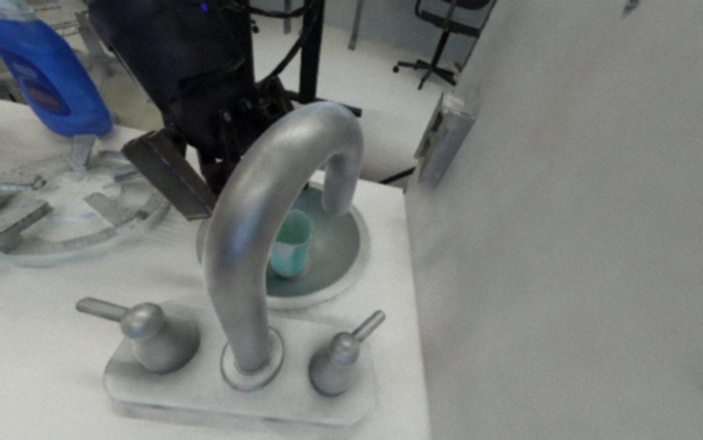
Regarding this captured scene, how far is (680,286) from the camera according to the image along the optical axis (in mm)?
66

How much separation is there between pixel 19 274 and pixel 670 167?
0.35 m

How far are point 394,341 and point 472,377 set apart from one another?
72mm

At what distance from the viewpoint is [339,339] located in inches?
5.08

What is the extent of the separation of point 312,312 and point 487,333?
0.412ft

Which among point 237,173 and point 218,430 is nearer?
point 237,173

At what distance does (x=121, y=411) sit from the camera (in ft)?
0.46

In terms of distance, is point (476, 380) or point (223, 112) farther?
point (223, 112)

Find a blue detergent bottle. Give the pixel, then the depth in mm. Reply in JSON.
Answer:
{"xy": [55, 94], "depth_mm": 240}

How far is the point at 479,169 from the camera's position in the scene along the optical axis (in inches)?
6.69

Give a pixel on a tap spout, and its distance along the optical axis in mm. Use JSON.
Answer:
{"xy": [317, 129], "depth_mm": 76}

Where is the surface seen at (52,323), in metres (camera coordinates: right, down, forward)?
(-0.194, 0.067, 0.162)

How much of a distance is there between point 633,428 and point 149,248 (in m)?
0.29

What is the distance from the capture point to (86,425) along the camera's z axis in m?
0.14

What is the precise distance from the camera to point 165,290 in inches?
7.46

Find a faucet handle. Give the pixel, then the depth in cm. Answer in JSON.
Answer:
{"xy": [149, 328], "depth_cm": 11.8}

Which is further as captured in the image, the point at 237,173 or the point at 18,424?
the point at 18,424

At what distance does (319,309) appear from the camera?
20.5 centimetres

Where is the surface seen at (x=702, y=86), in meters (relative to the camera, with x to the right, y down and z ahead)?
(0.098, -0.037, 0.069)

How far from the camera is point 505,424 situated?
111 millimetres
